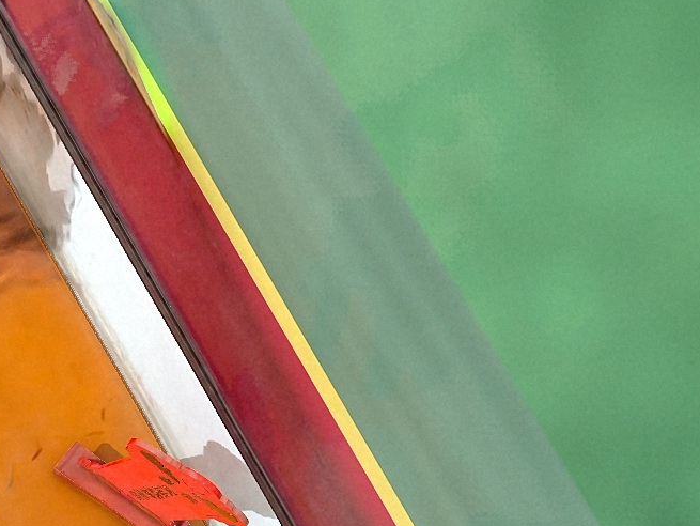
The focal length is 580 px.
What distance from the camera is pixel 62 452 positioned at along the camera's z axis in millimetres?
756

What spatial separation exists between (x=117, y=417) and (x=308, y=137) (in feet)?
2.053

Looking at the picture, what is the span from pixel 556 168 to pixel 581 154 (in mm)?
13

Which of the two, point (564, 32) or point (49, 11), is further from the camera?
point (49, 11)

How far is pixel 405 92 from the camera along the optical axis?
29.5 cm

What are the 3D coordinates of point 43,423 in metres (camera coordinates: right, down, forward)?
(-0.406, 0.213, 0.755)

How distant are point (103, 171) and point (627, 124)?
18.28 inches

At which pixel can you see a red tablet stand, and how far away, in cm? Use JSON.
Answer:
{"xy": [162, 508], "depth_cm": 68.4}

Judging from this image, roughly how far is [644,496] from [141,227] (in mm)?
442

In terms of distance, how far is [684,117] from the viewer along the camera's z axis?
0.220m

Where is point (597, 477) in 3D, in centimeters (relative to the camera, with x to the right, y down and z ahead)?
(12.8, 11.1, 30.5)

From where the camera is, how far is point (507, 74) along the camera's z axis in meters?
0.258

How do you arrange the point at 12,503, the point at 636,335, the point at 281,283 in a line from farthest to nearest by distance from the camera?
1. the point at 12,503
2. the point at 281,283
3. the point at 636,335

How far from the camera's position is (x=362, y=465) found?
0.440m

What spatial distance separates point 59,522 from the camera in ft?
2.382

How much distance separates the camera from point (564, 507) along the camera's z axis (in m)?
0.326

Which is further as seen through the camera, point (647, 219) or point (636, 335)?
point (636, 335)

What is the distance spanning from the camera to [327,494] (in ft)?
1.605
